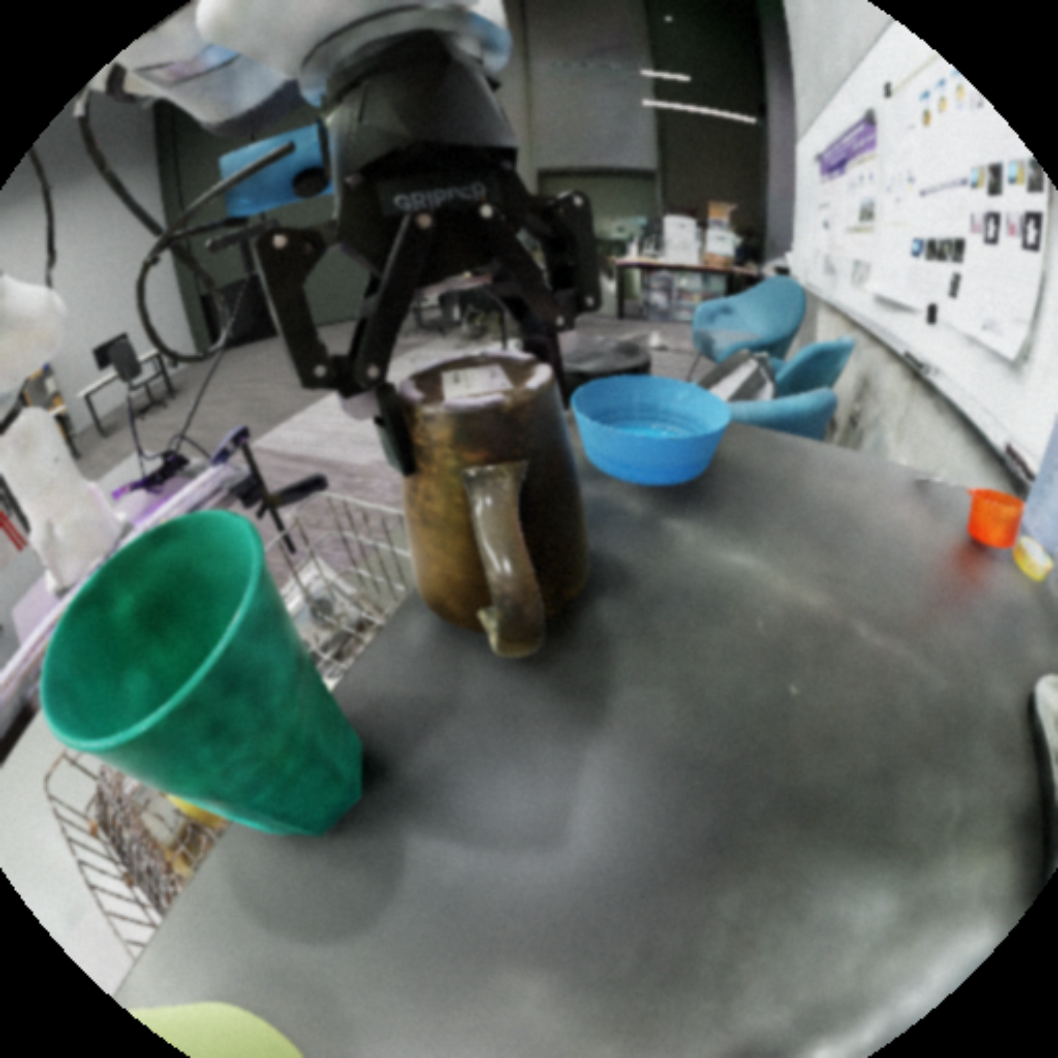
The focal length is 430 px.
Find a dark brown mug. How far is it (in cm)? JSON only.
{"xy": [492, 451], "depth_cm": 15.2}
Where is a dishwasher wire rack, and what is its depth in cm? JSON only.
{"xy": [137, 823], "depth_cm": 19.6}
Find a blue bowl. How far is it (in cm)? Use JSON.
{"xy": [625, 424], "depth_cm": 36.7}
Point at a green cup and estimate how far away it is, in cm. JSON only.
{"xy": [189, 685], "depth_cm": 6.5}
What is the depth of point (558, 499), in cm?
17.6
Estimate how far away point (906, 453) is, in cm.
90.4
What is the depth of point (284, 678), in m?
0.098
